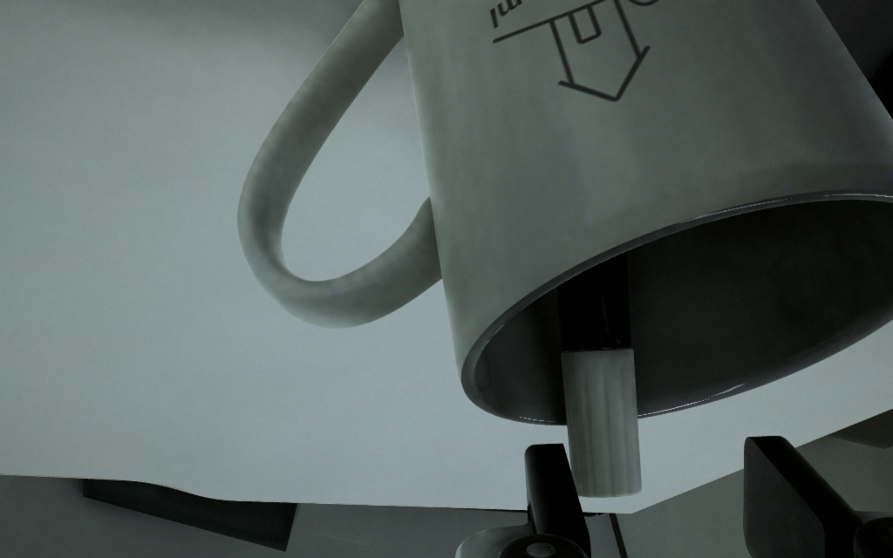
With respect to the fingers, the spot at pixel (x=207, y=142) is located on the left.
Relative to the jaws and in their own frame, the spot at pixel (x=585, y=290) is 1 cm to the left, 3 cm up and 2 cm forward.
The left/right gap between the gripper fingers and the spot at pixel (x=140, y=440) measures 21 cm to the left.
The approach depth from the fingertips to the spot at pixel (x=140, y=440) is about 30 cm.
Viewed through the wrist-mounted camera, the spot at pixel (x=207, y=142) is displaced vertically from the gripper's boresight by 6 cm up.
